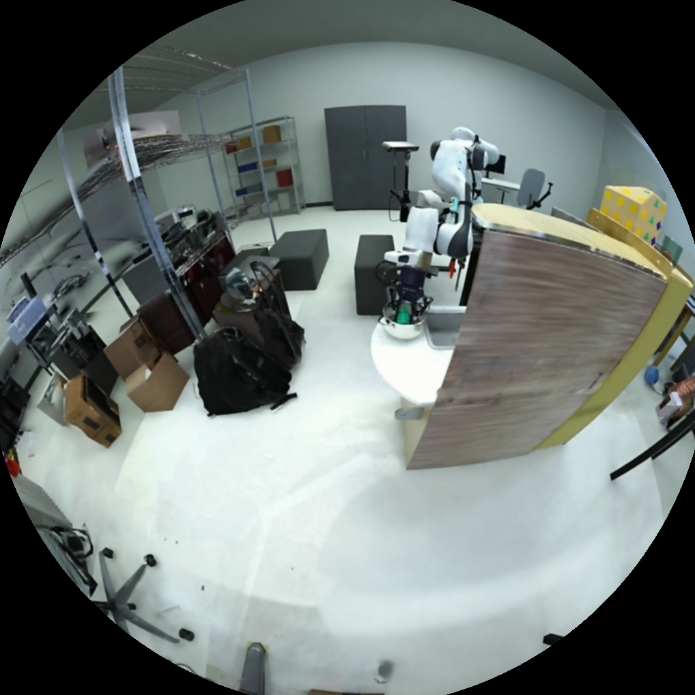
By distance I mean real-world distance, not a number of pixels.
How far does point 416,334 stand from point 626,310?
0.597 meters

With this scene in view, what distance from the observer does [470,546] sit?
684 mm

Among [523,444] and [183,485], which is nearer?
[523,444]

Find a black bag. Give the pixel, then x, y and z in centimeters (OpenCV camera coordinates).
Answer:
(289, 336), at (-29.3, -5.7, 122.9)

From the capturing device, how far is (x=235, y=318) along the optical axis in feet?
3.775

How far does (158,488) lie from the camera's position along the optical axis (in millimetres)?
883

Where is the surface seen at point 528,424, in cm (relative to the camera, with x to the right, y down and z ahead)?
(61.1, 26.0, 66.2)

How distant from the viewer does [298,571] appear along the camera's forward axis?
67.8cm

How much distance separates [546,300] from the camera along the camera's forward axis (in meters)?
0.330

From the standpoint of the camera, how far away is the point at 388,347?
2.293ft

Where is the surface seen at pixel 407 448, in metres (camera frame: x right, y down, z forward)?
(0.247, 0.416, 0.945)

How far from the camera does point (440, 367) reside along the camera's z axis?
635 millimetres

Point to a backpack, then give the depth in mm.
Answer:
(226, 357), 1031 mm

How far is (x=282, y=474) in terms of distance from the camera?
3.221 feet

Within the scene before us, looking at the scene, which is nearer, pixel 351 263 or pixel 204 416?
pixel 204 416

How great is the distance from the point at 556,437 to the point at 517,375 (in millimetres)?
732

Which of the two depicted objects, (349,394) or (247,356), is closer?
(247,356)

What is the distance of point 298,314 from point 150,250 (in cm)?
110.1

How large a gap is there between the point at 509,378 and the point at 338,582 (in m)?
0.923
